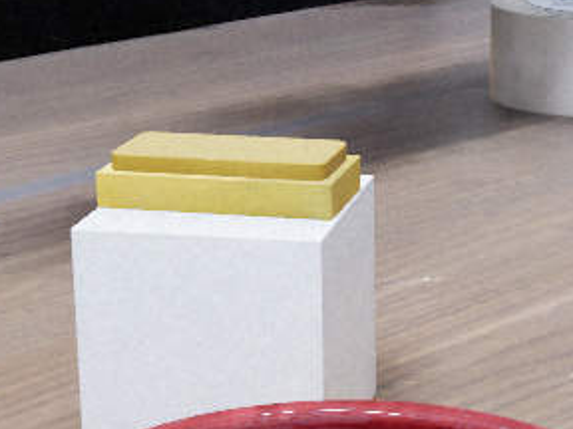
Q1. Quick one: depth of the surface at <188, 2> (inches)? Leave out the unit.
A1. 45.0

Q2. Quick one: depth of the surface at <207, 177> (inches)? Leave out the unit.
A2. 18.2

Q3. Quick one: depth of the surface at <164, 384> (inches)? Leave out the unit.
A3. 18.1

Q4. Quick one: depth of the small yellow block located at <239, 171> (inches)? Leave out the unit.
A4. 18.1

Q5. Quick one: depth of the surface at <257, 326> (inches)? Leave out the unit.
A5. 17.6

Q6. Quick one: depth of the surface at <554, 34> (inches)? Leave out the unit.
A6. 33.7

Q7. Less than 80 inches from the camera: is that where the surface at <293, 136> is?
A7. Yep

